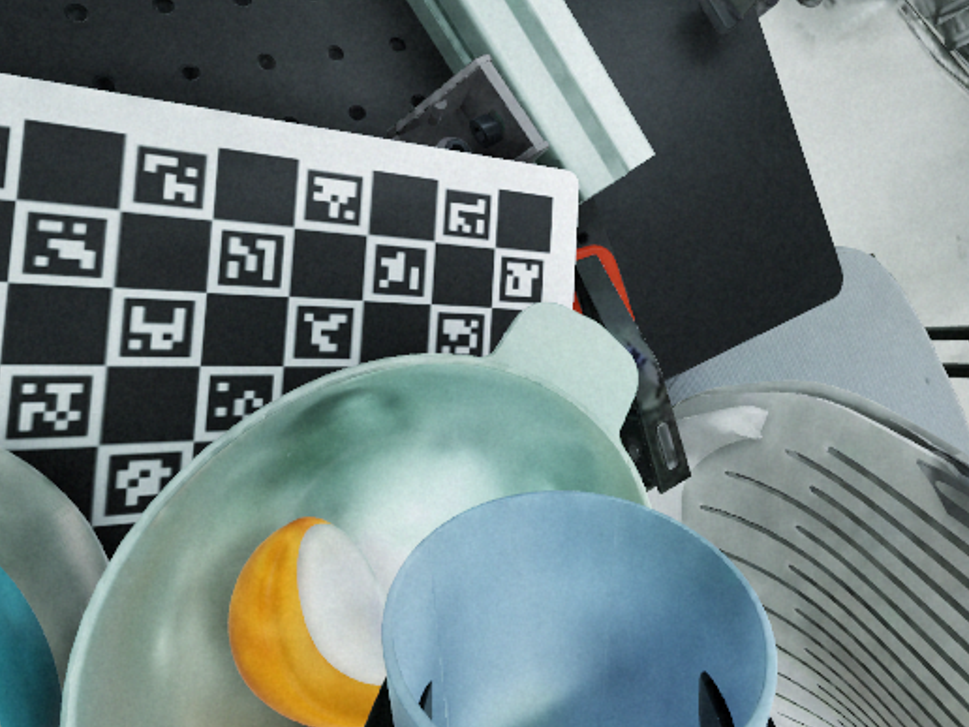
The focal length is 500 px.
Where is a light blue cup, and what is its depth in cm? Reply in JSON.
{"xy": [586, 602], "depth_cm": 8.9}
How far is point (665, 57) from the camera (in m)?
0.278
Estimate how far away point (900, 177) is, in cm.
153.5
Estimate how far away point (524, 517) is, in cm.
8.7
